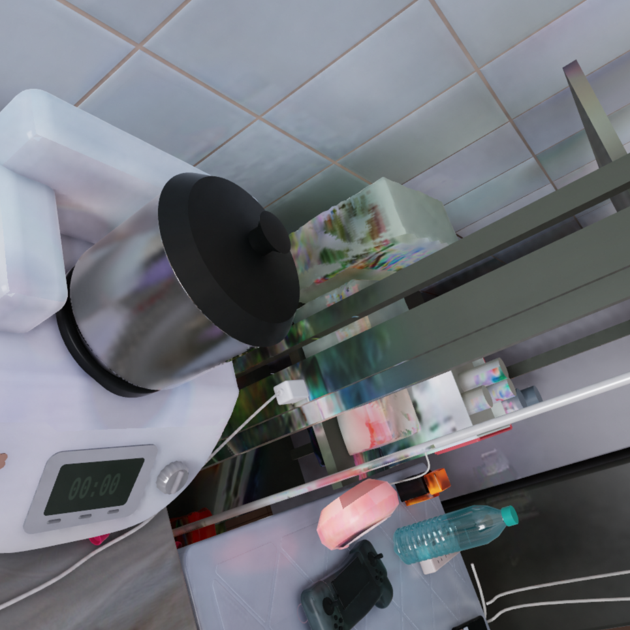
The straight-line distance between the spot at (389, 165) and the black game controller @ (347, 605) is 711 millimetres.
Measured from the camera, the water bottle @ (449, 531) is 1034 millimetres away.
The camera is separated from the black game controller @ (347, 605) by 860 millimetres.
The water bottle @ (449, 531) and the spot at (126, 577) sit about 613 millimetres from each other.
Of the spot at (616, 441) and the metal pot @ (113, 313), nearest the camera position is the metal pot @ (113, 313).
The photo places the container @ (246, 293) at a depth of 461 millimetres.
The range from the camera to the spot at (20, 337) is 477 millimetres.
